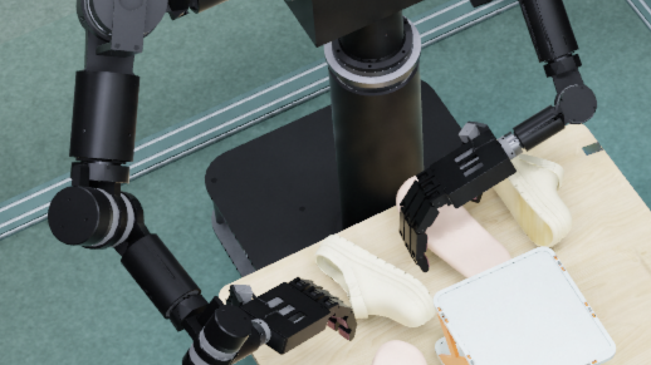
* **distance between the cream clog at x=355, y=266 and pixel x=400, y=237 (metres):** 0.17
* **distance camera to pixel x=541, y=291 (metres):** 4.21
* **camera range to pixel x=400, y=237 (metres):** 4.50
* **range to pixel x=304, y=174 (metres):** 4.89
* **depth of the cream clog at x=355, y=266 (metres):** 4.36
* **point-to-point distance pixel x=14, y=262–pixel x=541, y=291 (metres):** 1.53
